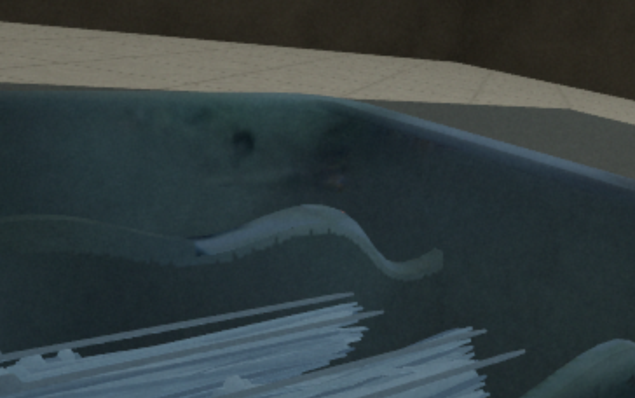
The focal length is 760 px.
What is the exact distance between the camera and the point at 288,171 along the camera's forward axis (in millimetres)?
393

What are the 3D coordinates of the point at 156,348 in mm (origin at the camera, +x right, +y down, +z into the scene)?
(-42, 40, 206)

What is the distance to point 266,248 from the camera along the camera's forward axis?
0.860 feet

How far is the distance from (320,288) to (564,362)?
3.66 inches

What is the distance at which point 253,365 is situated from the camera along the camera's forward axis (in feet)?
0.677

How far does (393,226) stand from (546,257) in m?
0.089

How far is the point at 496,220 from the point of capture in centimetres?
29.4

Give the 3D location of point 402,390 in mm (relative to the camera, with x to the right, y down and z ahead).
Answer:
(21, 48, 186)

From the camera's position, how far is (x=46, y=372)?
189 mm

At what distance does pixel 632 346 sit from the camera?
0.173 meters

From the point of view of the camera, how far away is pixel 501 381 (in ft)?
0.929

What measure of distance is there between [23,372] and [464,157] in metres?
0.189

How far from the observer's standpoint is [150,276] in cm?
24.0

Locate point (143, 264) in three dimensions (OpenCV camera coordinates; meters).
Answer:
(-0.051, 0.020, 0.238)

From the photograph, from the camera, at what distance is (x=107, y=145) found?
1.108 ft
